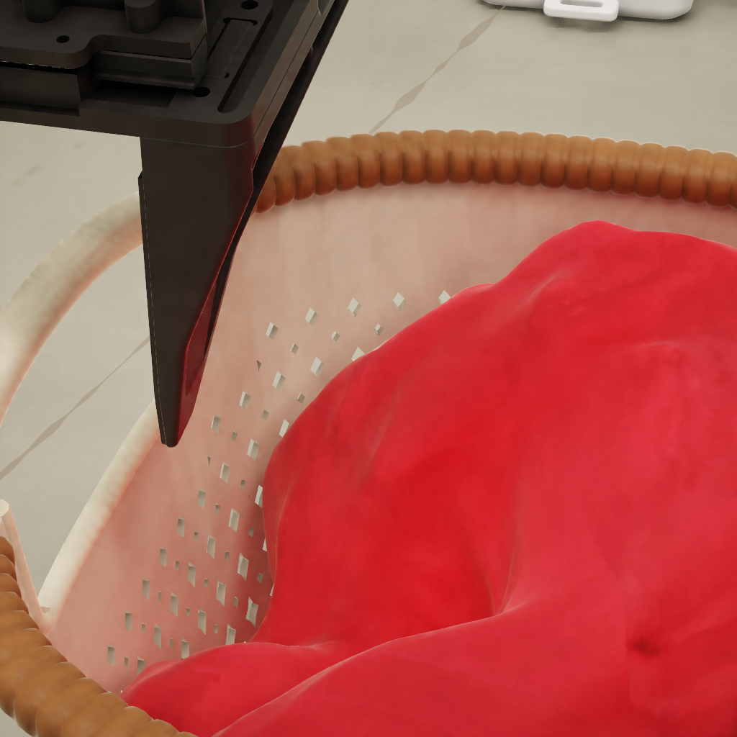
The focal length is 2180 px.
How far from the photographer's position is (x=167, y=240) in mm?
411

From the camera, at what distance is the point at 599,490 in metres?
0.413

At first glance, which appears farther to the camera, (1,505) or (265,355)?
(265,355)

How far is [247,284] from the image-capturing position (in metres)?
0.518

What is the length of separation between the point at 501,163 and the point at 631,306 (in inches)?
3.55

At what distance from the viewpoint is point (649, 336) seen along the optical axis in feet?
1.408

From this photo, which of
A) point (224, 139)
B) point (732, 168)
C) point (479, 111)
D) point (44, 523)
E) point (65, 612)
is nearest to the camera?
point (224, 139)

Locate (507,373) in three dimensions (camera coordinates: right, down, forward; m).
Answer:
(0.028, 0.001, 0.441)

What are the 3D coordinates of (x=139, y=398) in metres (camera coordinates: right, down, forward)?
(-0.072, 0.009, 0.690)

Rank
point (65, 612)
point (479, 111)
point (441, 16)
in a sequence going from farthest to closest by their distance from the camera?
1. point (441, 16)
2. point (479, 111)
3. point (65, 612)

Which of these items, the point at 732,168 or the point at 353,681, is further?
the point at 732,168

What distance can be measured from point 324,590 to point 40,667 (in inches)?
4.83

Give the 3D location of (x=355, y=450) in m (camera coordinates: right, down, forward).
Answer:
(-0.003, 0.018, 0.485)

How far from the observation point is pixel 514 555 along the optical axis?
0.436 metres

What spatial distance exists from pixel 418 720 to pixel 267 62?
0.406ft

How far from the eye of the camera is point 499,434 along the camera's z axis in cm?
44.2

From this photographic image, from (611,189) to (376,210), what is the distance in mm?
56

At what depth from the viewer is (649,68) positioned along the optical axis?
863 mm

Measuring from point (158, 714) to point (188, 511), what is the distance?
87 mm

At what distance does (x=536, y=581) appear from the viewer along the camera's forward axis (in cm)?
41.6

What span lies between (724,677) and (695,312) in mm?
76

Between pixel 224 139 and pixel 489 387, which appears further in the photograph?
pixel 489 387

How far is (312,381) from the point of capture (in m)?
0.542
